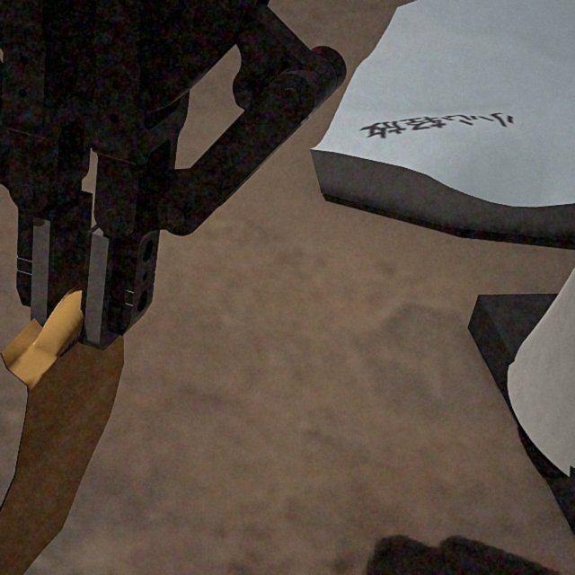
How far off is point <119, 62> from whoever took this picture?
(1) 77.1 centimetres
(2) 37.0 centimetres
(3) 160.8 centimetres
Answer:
2
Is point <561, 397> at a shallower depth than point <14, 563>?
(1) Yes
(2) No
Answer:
2
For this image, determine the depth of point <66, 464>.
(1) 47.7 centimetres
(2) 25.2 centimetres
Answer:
1
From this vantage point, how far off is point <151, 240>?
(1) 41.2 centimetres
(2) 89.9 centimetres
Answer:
1
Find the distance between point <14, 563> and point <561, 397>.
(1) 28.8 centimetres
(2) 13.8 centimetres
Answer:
1
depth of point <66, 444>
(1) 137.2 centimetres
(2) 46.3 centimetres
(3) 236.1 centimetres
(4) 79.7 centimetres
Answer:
2
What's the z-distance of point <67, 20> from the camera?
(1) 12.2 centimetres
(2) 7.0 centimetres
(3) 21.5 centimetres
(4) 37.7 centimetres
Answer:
4
